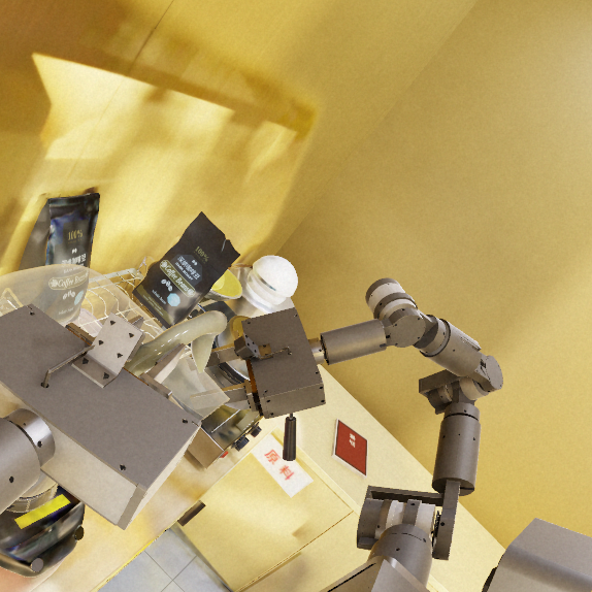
The camera is separated from pixel x=563, y=42 by 1.48 meters.
Relative to the camera, the dark red booklet at x=353, y=447 sits at a depth of 1.67 meters.
The black coffee bag at x=207, y=261 appears at a camera distance of 0.99 meters.
Looking through the camera, pixel x=543, y=259 is about 1.64 meters away.
In this image, the depth of pixel x=432, y=190 is roughly 1.74 meters.
The distance from the camera to pixel x=255, y=546 is 1.62 meters.
Relative to the camera, pixel x=365, y=204 sits at a depth of 1.84 meters.
